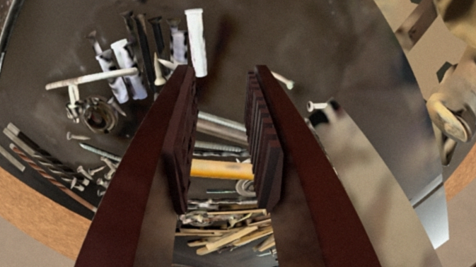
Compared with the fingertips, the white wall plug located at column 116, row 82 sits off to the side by 6.3 cm left.
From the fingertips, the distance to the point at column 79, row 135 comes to 13.5 cm.
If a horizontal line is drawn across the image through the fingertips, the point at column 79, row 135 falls below it.
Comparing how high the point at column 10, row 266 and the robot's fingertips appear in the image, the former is lower.
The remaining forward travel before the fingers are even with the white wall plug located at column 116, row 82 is 4.6 cm.
